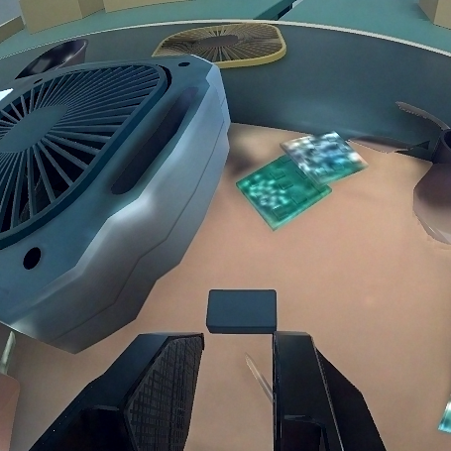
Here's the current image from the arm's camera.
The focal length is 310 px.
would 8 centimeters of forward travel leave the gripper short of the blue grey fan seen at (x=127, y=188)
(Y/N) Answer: N.
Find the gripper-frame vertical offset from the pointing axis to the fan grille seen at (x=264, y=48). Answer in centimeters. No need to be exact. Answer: Up: 20 centimeters.
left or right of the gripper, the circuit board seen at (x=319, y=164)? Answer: Right.
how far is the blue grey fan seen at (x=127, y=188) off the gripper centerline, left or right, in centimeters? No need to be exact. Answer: Left: 5 centimeters.
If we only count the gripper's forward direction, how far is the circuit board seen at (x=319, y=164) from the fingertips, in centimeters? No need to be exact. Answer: 9 centimeters.
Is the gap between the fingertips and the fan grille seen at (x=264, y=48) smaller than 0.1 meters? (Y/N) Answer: N.
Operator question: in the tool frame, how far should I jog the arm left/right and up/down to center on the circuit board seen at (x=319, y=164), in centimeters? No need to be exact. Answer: Right: 4 centimeters, then up: 6 centimeters.
